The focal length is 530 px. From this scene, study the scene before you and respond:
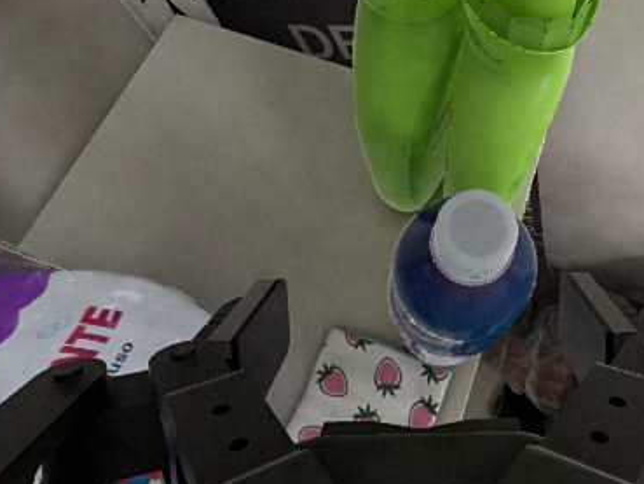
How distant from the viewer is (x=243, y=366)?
0.123 metres

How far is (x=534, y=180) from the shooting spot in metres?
0.690

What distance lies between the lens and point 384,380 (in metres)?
0.434

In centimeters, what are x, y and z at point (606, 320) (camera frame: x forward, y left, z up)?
(10.7, -6.4, -1.6)

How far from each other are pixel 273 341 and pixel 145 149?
0.444m

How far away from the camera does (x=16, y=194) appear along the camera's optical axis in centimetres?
53.8

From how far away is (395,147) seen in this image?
31.9 centimetres

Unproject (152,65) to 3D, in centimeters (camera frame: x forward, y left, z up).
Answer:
(56.9, 15.9, 19.2)

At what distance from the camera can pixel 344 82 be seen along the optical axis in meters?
0.518

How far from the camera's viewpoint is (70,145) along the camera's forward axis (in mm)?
564

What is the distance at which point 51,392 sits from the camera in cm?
10.7

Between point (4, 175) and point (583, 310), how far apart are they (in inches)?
20.40
